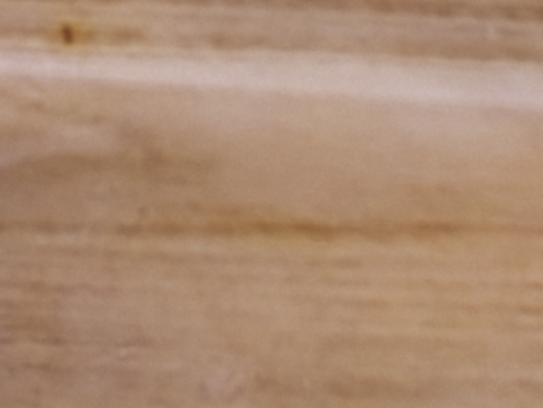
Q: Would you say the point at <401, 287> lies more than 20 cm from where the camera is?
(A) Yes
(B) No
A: A
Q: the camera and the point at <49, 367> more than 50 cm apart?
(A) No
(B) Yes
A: A
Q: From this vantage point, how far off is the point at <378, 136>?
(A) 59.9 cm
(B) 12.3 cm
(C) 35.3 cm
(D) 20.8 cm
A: C
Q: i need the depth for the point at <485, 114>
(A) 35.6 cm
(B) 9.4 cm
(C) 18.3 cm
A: A
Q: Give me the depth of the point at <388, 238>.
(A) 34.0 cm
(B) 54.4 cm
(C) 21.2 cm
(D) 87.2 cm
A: A
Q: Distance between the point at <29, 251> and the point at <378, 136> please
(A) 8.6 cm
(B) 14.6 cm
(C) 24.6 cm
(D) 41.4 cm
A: A
